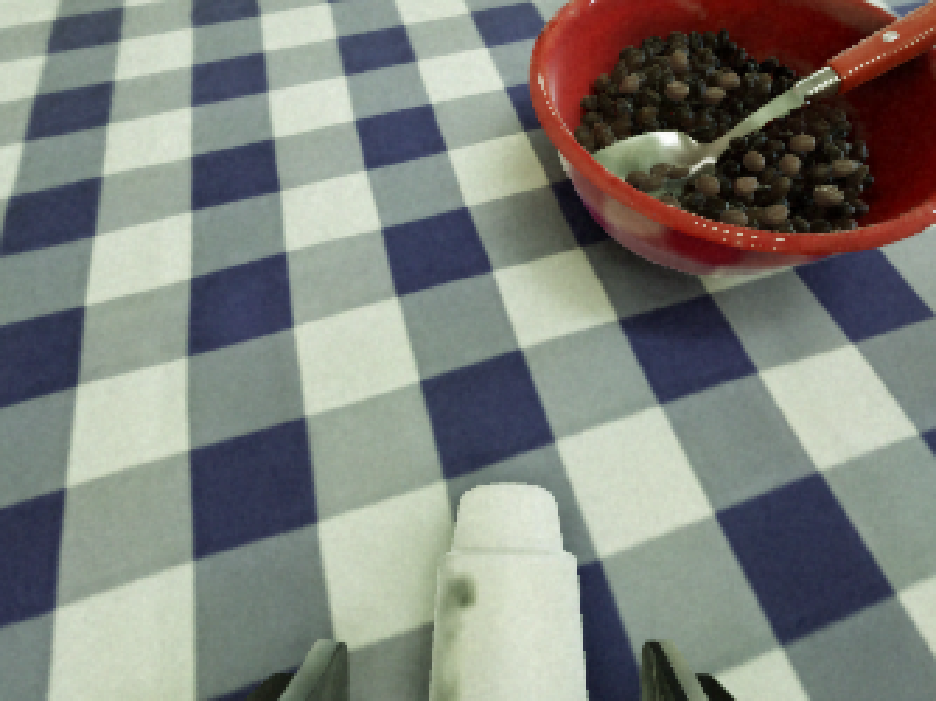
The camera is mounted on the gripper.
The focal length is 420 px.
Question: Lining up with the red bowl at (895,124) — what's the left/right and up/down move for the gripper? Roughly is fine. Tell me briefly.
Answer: 0.16 m to the right and 0.16 m up.

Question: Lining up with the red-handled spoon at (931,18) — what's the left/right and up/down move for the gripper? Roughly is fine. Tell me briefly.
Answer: 0.16 m to the right and 0.20 m up.

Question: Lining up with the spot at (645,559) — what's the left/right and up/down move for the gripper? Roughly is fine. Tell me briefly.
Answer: 0.05 m to the right and 0.00 m up.

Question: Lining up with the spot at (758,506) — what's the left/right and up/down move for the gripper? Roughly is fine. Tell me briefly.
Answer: 0.09 m to the right and 0.02 m up.

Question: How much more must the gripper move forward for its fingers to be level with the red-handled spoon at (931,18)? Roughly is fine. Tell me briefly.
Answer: 0.06 m more.

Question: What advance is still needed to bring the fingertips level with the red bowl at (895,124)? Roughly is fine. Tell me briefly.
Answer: 0.08 m from the fingertips.

